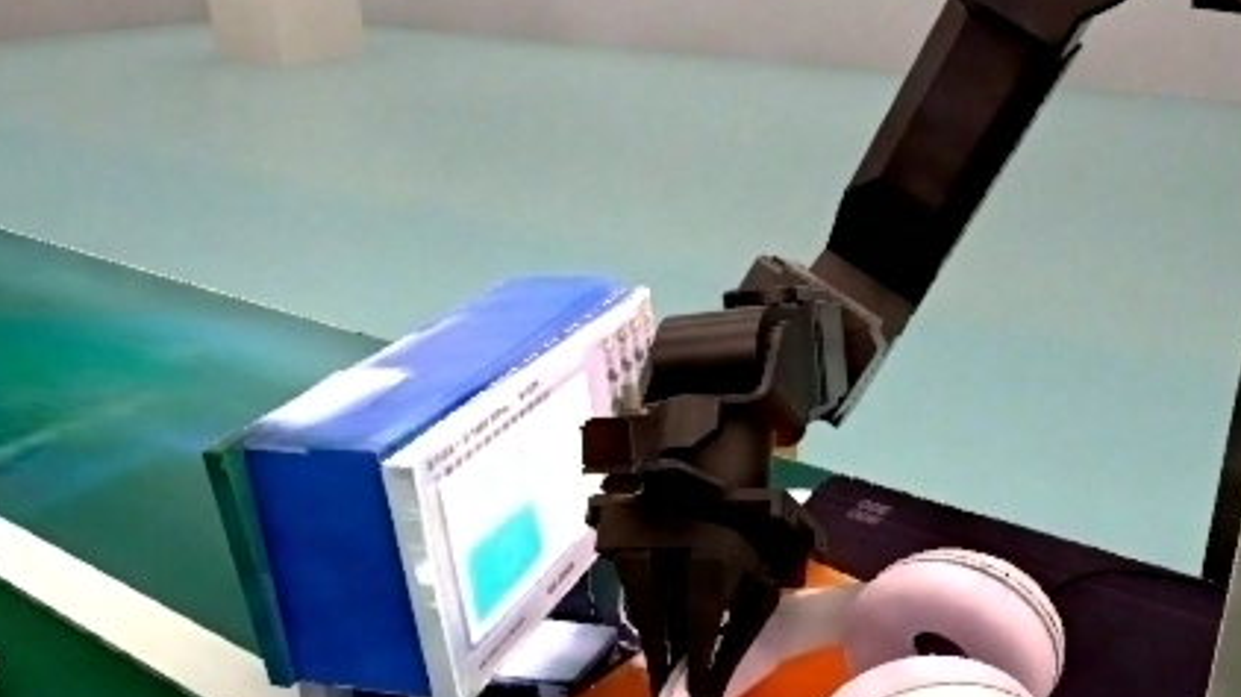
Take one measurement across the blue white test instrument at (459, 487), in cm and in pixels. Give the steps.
Physical size ≈ 19.0 cm
Opposite edges: (385, 349), (534, 626)
Size in the image = √((534 − 385)² + (626 − 349)²) = 315 px
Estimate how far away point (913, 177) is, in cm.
73.6
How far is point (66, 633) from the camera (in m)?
0.709
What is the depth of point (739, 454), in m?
0.525
